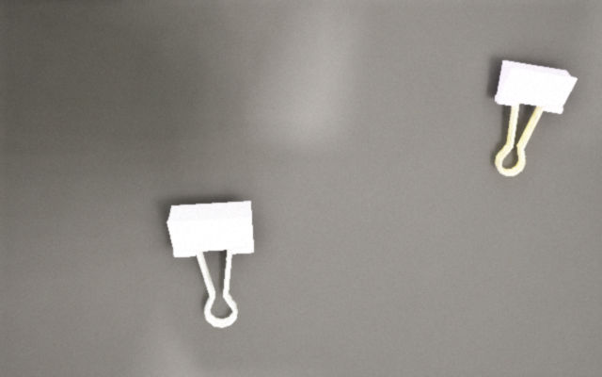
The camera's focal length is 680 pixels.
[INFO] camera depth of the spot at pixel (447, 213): 7 inches.
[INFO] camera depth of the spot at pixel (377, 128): 6 inches.
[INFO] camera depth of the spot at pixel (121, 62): 6 inches.
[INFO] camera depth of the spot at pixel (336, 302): 7 inches.
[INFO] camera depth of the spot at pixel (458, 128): 6 inches.
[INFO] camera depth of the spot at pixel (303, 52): 6 inches.
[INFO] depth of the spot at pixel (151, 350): 7 inches.
